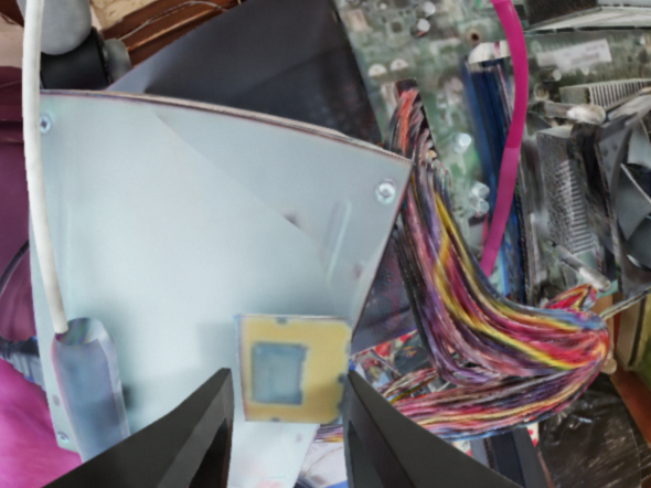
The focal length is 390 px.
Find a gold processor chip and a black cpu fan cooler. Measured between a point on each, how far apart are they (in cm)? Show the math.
Gold processor chip: at (269, 347), depth ≈ 10.2 cm
Black cpu fan cooler: at (630, 205), depth ≈ 11.7 cm
Gap across the image ≈ 15.0 cm
Depth gap = 11.7 - 10.2 = 1.5 cm
Total distance = √(gap across the image² + depth gap²) = √(15.0² + 1.5²) = 15.1 cm
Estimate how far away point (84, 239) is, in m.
0.104
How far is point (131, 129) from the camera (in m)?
0.091
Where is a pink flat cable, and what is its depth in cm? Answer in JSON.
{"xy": [518, 52], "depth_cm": 10.0}
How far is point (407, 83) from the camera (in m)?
0.140
